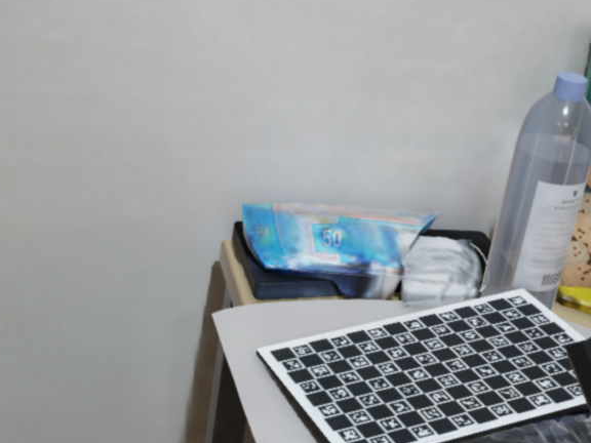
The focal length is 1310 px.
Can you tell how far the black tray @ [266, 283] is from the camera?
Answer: The camera is 1.34 m from the black tray @ [266, 283].
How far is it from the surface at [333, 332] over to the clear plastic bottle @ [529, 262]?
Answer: 0.23 m or so.
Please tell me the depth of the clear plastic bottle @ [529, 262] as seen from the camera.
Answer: Looks like 1.35 m.
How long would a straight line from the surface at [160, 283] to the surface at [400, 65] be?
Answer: They're about 0.37 m apart.
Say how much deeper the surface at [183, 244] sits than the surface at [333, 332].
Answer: Around 0.22 m deeper.
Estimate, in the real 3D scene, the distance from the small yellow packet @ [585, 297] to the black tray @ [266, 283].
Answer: 0.36 m or so.
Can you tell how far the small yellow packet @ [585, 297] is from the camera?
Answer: Close to 1.43 m.
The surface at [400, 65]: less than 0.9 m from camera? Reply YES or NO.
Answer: NO
